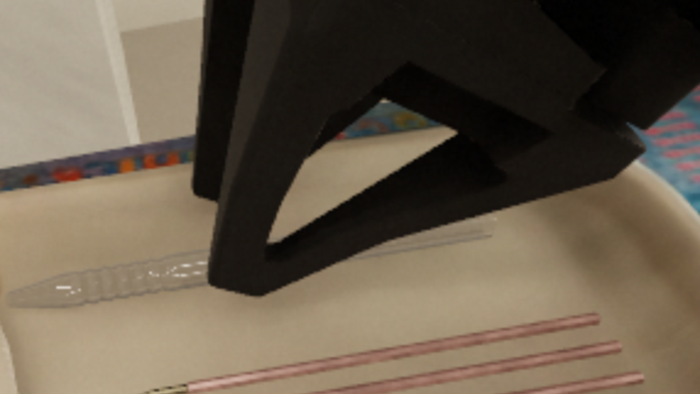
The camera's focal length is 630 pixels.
**How far is the clear tube near <170, 272> from me, looking through this camera (millimeters)? Tell me briefly.**
Close to 150 mm.

**distance from camera to the point at <64, 336> (millimeters)? Answer in a sentence.**
That's 143 mm.

**By how much does the camera's distance to the point at <647, 353> exceed its distance to the point at <556, 187> (millimeters)? Answer in a sentence.**
The point at <647, 353> sits 36 mm further back.

**How far into the scene is the point at <554, 94>, counting from the camera (millimeters)? Tell me briefly.**
Estimated at 98 mm.

**Estimate the camera's range to the point at <341, 187>. [millimeters] Answer in a sentence.**
It's about 178 mm away.

**How far is the point at <138, 174> from where the picture was taken (millimeters)? Tell me briefly.**
Maybe 167 mm.

